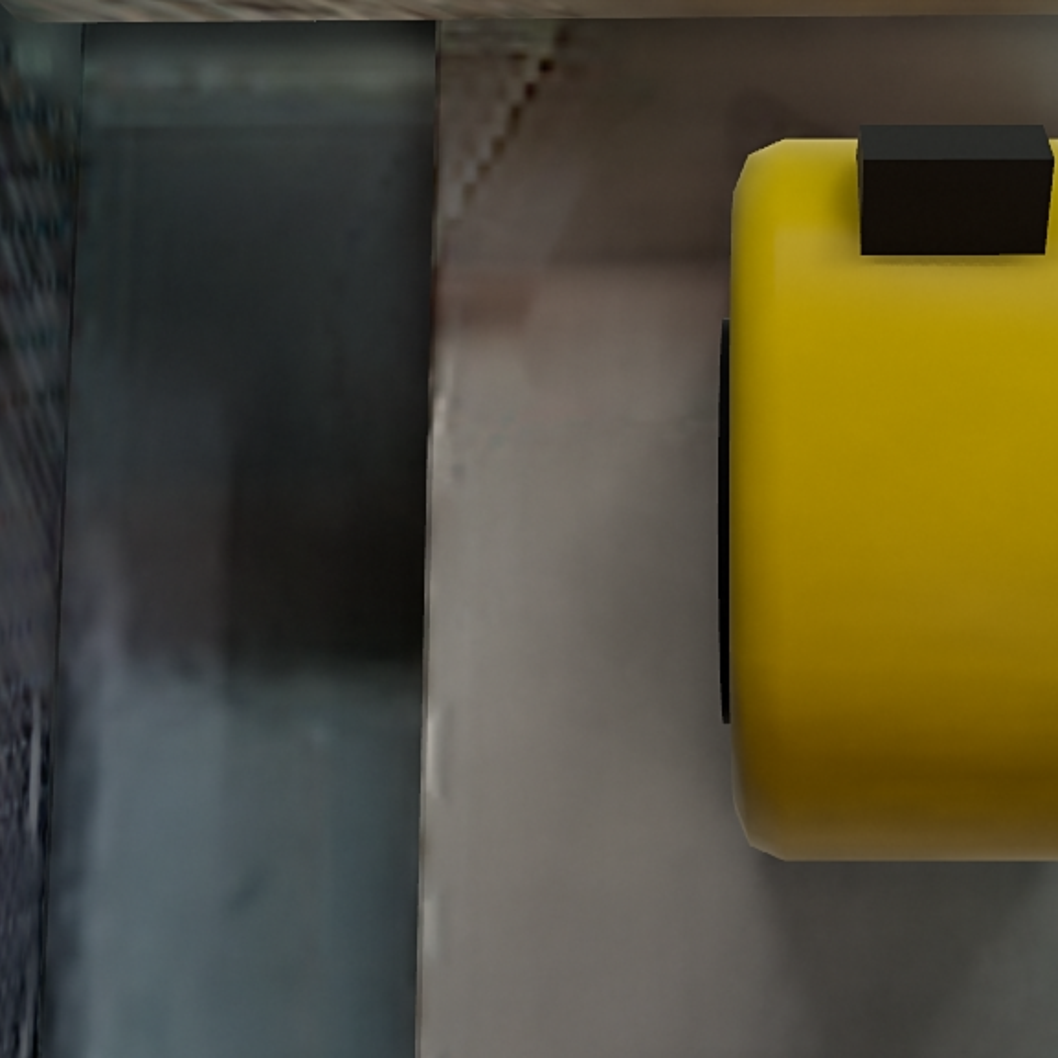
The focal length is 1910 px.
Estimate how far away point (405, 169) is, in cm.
21.3
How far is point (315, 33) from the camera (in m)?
0.215
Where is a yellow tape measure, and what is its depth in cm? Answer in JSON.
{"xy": [864, 518], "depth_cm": 13.3}
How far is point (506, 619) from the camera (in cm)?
18.9
